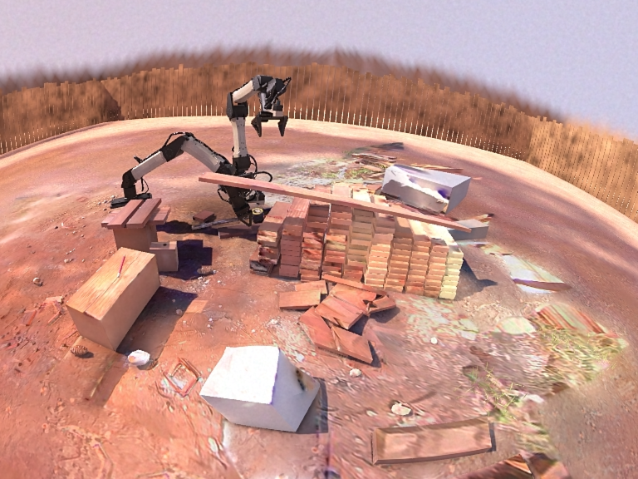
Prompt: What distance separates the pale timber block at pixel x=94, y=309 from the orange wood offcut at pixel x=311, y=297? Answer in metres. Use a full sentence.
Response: Going straight from the pale timber block at pixel x=94, y=309 to the orange wood offcut at pixel x=311, y=297 covers 0.629 m.

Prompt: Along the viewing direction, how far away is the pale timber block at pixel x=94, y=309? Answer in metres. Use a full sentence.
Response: Along the camera's viewing axis, the pale timber block at pixel x=94, y=309 is 0.554 m out.

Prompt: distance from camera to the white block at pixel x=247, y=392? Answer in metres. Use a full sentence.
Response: Along the camera's viewing axis, the white block at pixel x=247, y=392 is 0.481 m out.

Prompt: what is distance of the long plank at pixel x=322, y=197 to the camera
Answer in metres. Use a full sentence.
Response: The distance from the camera to the long plank at pixel x=322, y=197 is 0.862 m.

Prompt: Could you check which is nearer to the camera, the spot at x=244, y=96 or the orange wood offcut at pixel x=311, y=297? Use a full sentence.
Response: Of the spot at x=244, y=96 and the orange wood offcut at pixel x=311, y=297, the one in front from the camera's view is the orange wood offcut at pixel x=311, y=297.

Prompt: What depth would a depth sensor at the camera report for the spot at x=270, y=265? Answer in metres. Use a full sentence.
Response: The spot at x=270, y=265 appears at a camera distance of 1.021 m.

